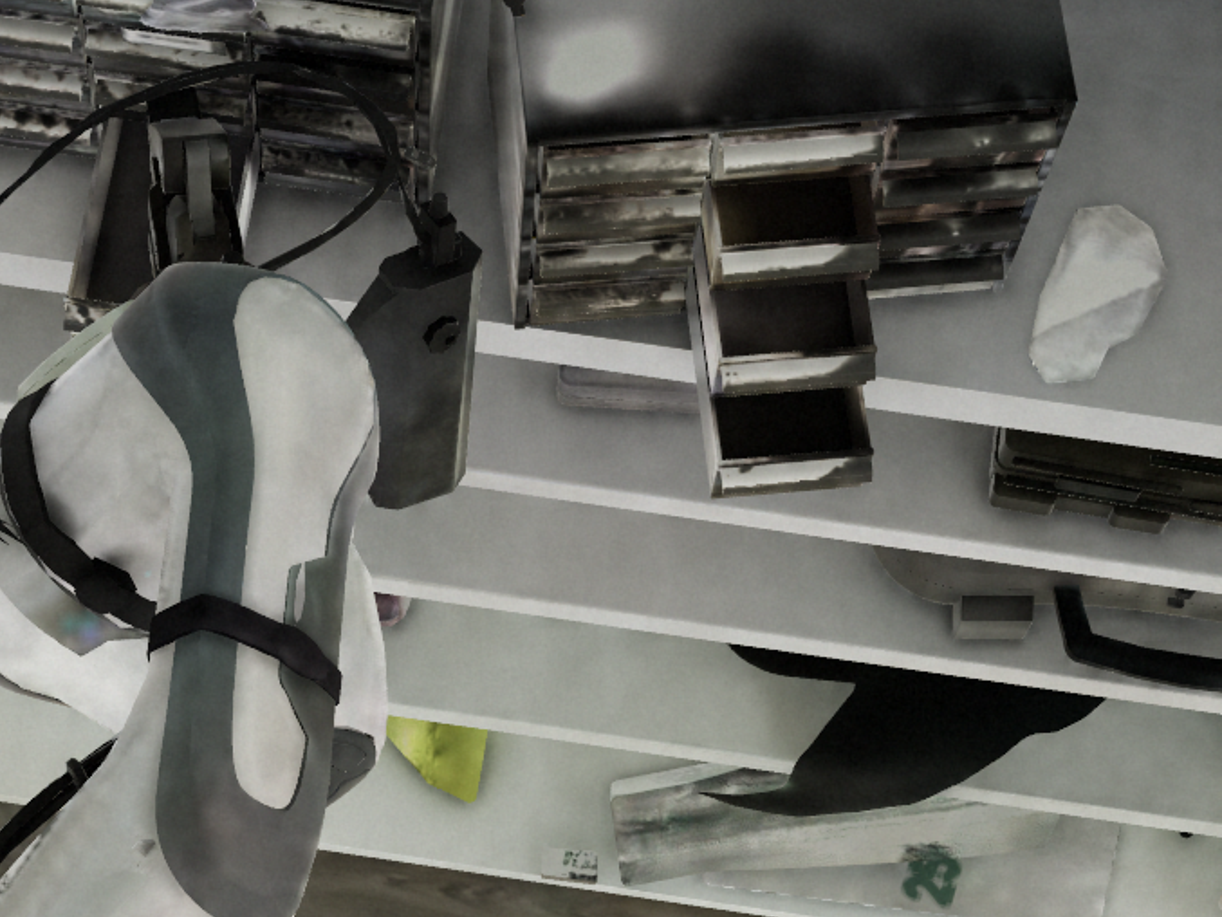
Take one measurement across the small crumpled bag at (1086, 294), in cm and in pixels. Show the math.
Actual size ≈ 4.7 cm
Edge pixels: (1047, 278), (1144, 319)
Size in pixels = √((1144 − 1047)² + (319 − 278)²) = 105 px
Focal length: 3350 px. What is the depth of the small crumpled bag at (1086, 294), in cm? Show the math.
Depth = focal length × actual size ÷ size in pixels = 3350 × 4.7 ÷ 105 = 150.0 cm
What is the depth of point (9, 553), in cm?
114.8
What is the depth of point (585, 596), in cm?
191.5
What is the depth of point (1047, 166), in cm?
138.9
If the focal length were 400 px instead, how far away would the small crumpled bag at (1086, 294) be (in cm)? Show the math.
Depth = focal length × actual size ÷ size in pixels = 400 × 4.7 ÷ 105 = 17.9 cm
